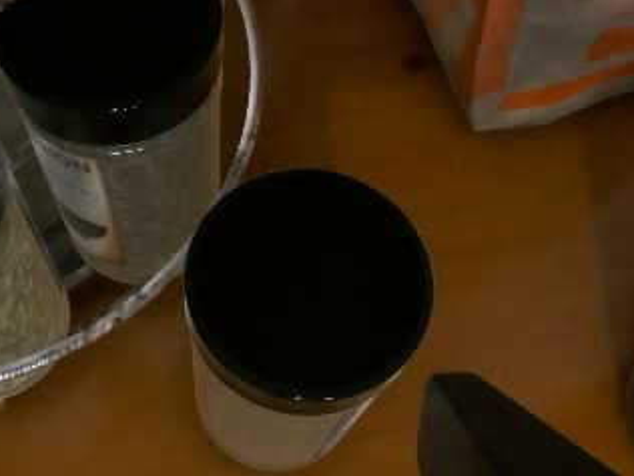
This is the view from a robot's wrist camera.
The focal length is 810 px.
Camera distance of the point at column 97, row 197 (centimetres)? 17.1 centimetres
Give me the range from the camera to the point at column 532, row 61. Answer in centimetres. 24.8 centimetres
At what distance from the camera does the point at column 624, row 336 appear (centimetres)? 24.7 centimetres
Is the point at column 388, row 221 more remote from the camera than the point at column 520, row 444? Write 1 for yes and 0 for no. 1
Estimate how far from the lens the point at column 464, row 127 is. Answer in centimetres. 27.0 centimetres
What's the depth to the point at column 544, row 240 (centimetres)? 25.6 centimetres
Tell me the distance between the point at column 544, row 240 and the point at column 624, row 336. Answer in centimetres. 3.5 centimetres
